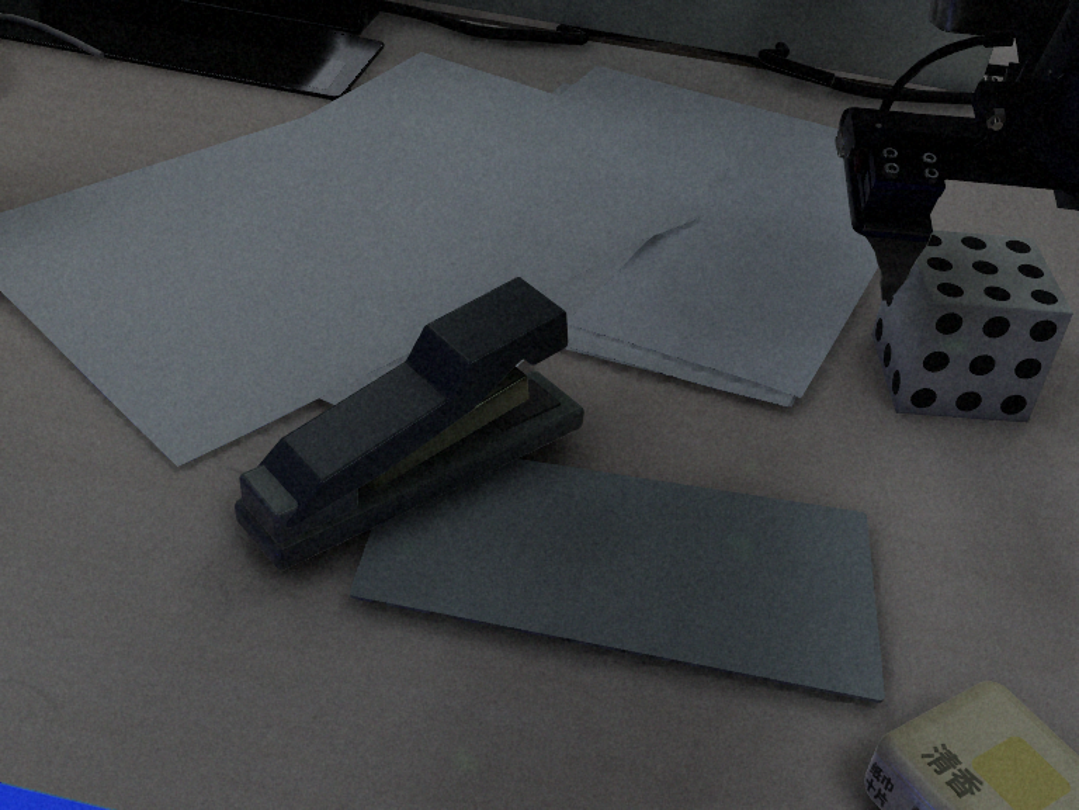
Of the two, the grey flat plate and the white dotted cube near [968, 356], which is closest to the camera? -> Closer: the grey flat plate
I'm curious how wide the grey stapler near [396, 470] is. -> Looks like 4.8 centimeters.
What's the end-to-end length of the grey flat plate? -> I'd guess 16.9 centimeters.
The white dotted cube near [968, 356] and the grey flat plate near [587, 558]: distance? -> Around 18.5 centimeters, point to point.
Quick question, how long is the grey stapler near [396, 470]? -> My estimate is 13.1 centimeters.
